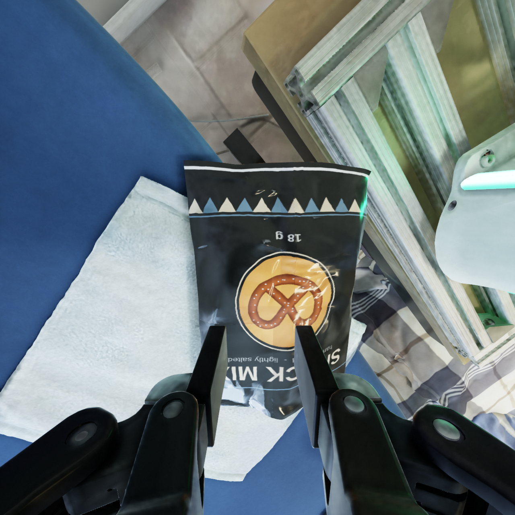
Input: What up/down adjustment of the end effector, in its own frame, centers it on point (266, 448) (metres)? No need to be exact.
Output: Move 0.19 m down.
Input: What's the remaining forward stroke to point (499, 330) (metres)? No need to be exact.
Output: About 0.21 m, forward only.
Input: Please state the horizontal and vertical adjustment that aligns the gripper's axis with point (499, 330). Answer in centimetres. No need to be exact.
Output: You'd move 36 cm right and 12 cm down.
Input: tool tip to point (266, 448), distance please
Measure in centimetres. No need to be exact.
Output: Point (266, 448) is 21 cm away.
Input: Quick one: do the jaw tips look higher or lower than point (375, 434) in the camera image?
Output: The jaw tips are higher in the camera image.
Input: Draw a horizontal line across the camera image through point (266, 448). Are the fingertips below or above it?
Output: The fingertips appear above point (266, 448) in the camera image.
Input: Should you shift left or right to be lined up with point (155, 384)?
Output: Hmm, left.
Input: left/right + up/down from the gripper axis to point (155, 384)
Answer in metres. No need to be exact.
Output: The gripper should go 0.08 m left and 0.08 m down.
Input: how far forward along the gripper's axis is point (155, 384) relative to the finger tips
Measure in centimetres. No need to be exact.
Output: Something like 6 cm.
